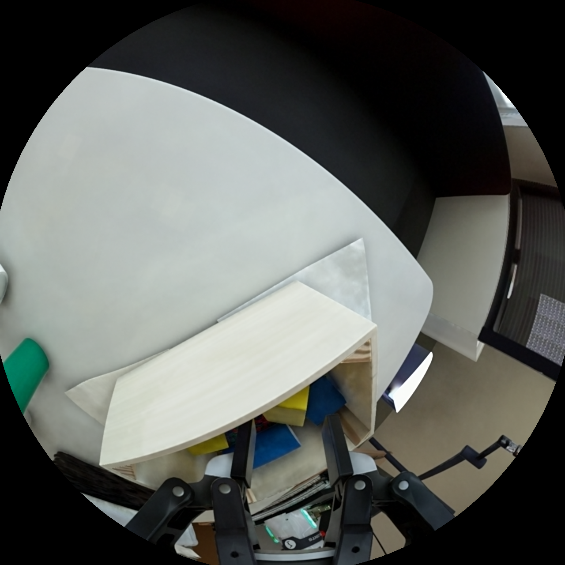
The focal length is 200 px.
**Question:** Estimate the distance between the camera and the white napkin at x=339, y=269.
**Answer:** 12.8 cm.

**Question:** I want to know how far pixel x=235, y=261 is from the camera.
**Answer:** 10.3 cm.

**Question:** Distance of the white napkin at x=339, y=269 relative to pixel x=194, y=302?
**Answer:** 9.1 cm.

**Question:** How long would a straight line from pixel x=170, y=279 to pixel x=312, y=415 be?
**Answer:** 13.4 cm.

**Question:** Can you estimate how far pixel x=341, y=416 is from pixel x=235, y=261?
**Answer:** 15.0 cm.

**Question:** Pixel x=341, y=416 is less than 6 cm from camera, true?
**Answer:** Nope.

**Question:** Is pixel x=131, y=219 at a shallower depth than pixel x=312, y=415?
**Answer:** Yep.

